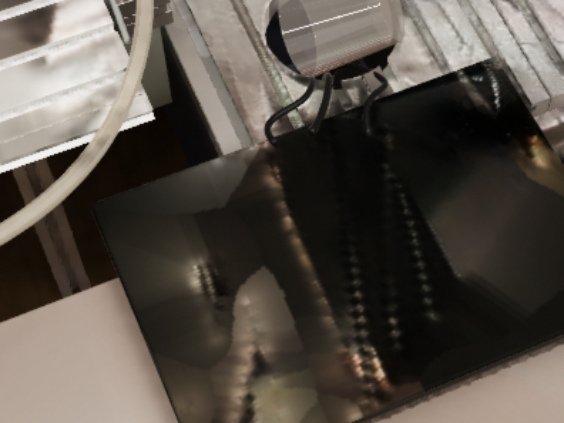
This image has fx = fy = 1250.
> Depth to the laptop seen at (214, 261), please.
84.4 centimeters
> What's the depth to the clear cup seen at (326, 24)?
91.3 centimeters
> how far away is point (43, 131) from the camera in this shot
82.6 centimeters
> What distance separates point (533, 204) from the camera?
86.2 centimeters
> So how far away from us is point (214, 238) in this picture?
85.3 centimeters
